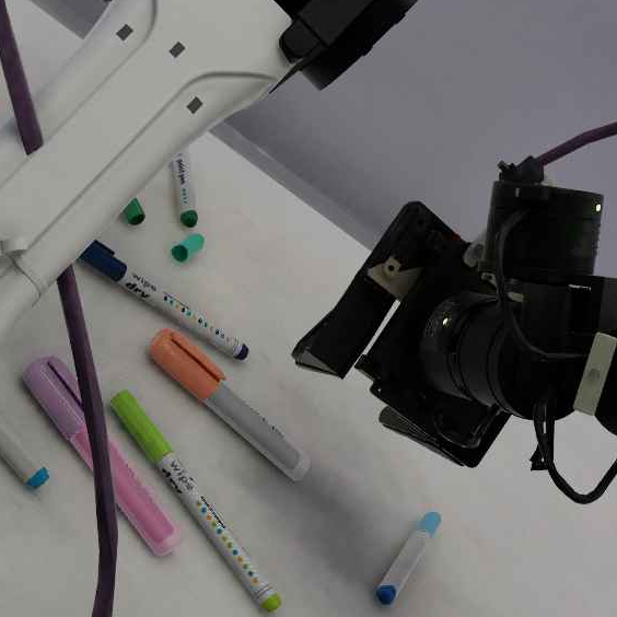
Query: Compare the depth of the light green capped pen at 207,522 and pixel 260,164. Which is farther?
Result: I'd go with pixel 260,164.
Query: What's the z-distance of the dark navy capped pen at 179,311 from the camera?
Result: I'd say 1139 millimetres.
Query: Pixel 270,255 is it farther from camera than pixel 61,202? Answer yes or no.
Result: yes
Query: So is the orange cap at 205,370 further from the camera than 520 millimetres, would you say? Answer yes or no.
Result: yes
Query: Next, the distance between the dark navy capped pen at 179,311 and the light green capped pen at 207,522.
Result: Estimated: 177 millimetres.
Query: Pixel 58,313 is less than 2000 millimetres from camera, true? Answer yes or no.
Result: yes
